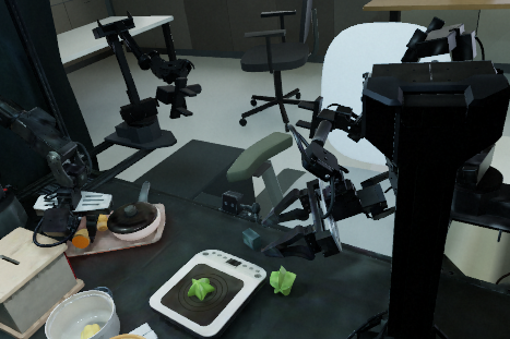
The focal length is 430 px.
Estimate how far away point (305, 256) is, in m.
0.629
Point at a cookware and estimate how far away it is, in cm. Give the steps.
Pixel: (142, 218)
Endpoints: (107, 226), (157, 209)
Size in the image = sqrt((157 - 107)**2 + (226 - 209)**2) = 53 px
True size ~ 11.5 cm
Depth = focal length * true size / size in the image = 430 * 11.5 / 53 = 93.3 cm
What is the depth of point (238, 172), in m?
1.315
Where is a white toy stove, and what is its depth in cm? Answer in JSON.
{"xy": [245, 280], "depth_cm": 76.8}
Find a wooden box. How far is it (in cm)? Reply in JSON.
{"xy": [16, 269], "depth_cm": 76.2}
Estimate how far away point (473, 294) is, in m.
0.716
